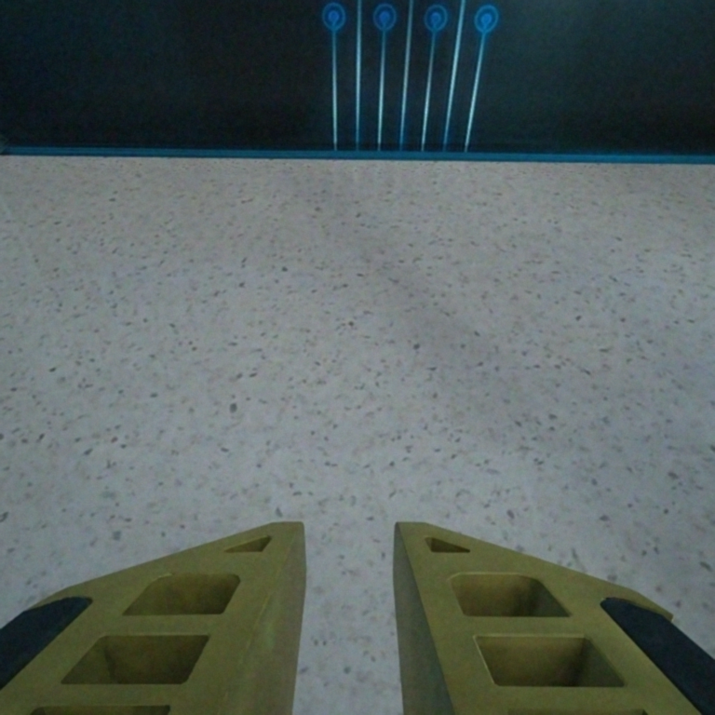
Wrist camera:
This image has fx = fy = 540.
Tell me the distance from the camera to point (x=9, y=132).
~445 mm.
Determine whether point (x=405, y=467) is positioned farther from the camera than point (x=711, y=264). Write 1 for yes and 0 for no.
0
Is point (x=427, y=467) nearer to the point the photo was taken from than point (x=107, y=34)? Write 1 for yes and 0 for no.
1
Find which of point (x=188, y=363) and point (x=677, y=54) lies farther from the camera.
Point (x=677, y=54).
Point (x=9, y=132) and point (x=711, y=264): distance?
~533 mm.
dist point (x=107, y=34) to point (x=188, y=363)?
~292 mm.
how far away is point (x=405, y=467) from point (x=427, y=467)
~9 mm.
